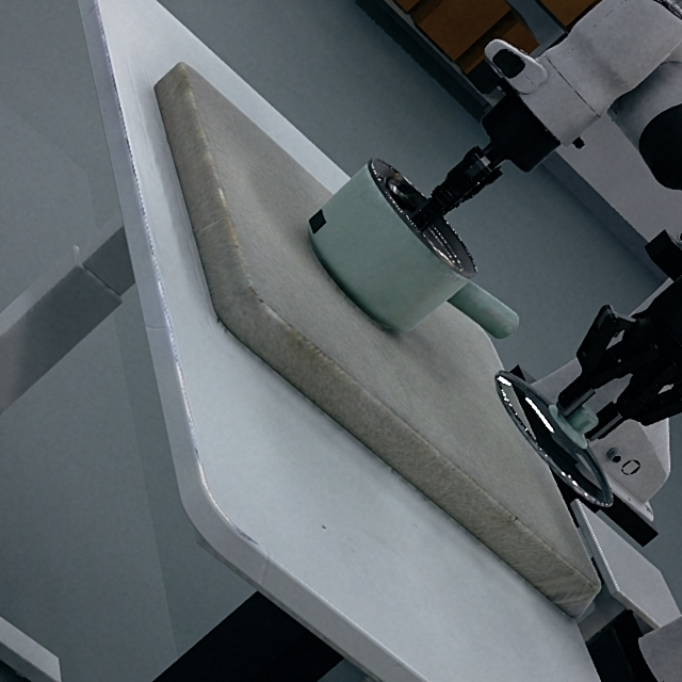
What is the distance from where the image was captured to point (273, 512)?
6.319 feet

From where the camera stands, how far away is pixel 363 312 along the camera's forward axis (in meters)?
2.419

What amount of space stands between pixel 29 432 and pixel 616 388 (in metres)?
1.315

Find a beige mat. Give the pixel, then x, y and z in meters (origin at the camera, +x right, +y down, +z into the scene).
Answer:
(478, 470), at (0.132, 0.124, 2.338)

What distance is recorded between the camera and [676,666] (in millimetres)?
2429

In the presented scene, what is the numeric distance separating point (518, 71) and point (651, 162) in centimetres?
16.3

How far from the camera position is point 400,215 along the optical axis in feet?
7.787

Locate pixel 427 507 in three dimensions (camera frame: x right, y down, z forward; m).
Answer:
(0.081, 0.156, 2.286)

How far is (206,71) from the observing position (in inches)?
111.99

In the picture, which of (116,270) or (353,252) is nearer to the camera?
(353,252)

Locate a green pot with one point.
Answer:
[362,264]

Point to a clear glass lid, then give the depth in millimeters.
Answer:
[569, 445], 2183 millimeters

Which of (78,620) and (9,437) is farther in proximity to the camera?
(9,437)

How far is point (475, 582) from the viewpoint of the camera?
2.237 m

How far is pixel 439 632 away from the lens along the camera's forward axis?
2.046 m

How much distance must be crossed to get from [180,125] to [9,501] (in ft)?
4.184

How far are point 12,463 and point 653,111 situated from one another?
1560 mm

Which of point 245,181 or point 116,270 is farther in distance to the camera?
point 116,270

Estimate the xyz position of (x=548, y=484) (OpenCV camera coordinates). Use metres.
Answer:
(0.215, 0.149, 2.527)

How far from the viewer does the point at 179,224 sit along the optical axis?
2.297 metres
